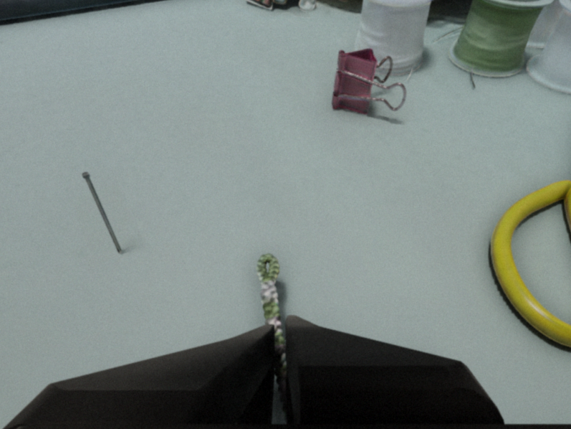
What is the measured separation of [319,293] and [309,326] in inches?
2.86

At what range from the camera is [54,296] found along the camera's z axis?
15.2 centimetres

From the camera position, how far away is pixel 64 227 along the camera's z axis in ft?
0.57

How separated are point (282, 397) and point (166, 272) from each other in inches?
2.98

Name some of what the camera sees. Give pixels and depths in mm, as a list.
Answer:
- green thread spool [495,18]: 230 mm
- pink binder clip [362,61]: 205 mm

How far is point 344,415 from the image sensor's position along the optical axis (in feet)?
0.12

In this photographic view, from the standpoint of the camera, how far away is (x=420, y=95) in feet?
0.78

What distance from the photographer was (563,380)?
4.98 inches

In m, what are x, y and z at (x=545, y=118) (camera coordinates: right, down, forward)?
(0.154, -0.056, 0.221)

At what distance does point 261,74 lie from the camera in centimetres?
25.6

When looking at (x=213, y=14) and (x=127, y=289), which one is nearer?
(x=127, y=289)

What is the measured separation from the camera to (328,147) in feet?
0.68

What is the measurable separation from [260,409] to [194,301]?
64 millimetres

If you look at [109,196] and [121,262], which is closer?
[121,262]

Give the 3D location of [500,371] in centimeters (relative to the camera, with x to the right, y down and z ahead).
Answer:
(7.4, 5.4, 12.9)

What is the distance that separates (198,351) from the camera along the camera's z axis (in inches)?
2.55

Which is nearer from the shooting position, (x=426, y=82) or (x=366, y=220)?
(x=366, y=220)

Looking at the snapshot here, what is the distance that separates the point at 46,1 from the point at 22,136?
0.513 ft
